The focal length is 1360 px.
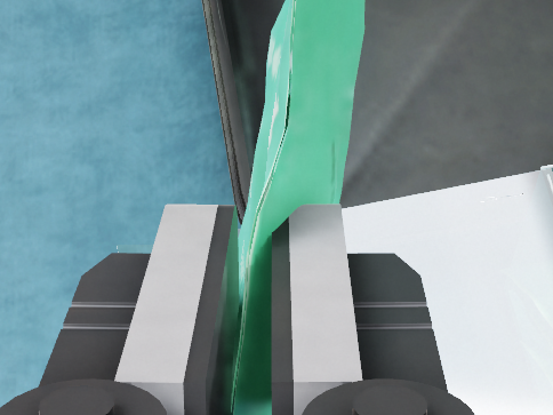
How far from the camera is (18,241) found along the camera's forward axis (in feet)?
1.373

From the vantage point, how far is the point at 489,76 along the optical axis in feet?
1.408

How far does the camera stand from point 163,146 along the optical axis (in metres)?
0.428

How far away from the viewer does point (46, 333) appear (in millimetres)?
408

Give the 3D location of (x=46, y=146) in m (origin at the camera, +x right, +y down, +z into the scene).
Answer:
(-0.073, -0.019, 0.430)

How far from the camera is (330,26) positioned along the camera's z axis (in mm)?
130

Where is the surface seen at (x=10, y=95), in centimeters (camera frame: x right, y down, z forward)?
(-8.5, -3.6, 43.7)

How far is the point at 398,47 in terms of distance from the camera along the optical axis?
0.434 m

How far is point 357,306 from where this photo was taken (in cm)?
11.9

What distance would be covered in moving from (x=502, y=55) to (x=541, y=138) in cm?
3.2

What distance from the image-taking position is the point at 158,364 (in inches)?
3.96

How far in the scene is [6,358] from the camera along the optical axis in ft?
1.329

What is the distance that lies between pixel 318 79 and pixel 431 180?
0.289 metres

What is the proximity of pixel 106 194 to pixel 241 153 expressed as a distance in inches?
1.89

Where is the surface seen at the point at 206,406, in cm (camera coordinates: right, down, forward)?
(-0.5, 1.4, 9.9)
